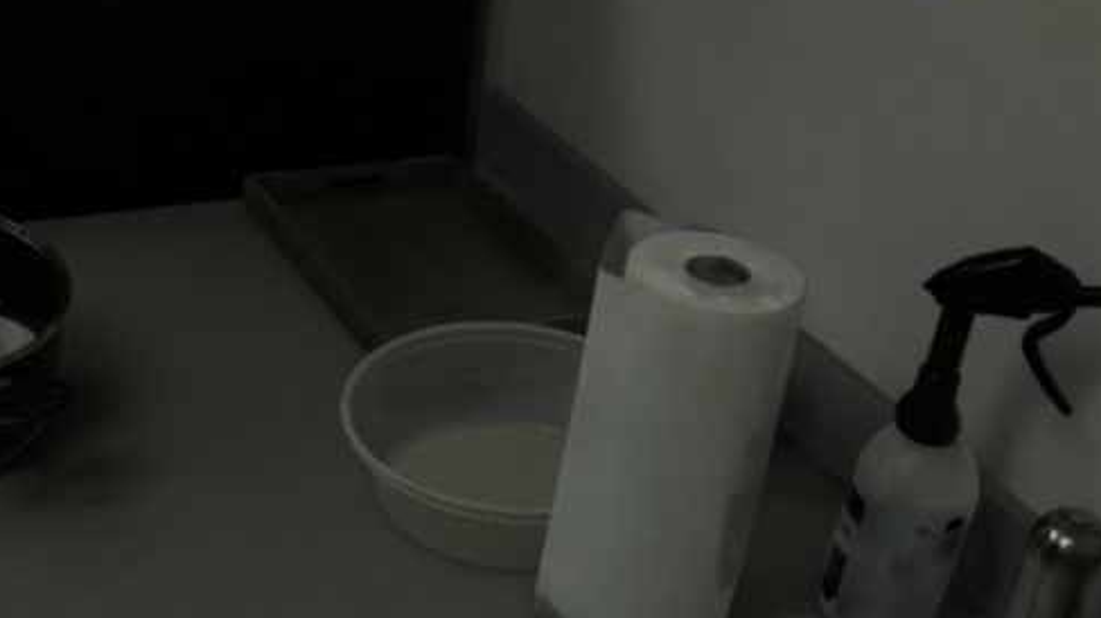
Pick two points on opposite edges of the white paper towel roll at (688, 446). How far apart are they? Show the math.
True span ≈ 13.1 cm
Edge pixels: (570, 419), (766, 464)
Apparent span = √((766 - 570)² + (464 - 419)²) = 201 px
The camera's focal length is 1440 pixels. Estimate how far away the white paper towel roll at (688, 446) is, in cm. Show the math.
Depth = focal length · true span / apparent span = 1440 · 13.1 / 201 = 93.9 cm
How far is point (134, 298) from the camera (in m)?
1.337
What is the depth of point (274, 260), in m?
1.437
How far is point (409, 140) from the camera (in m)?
1.707
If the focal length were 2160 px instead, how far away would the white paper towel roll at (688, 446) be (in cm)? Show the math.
Depth = focal length · true span / apparent span = 2160 · 13.1 / 201 = 140.8 cm
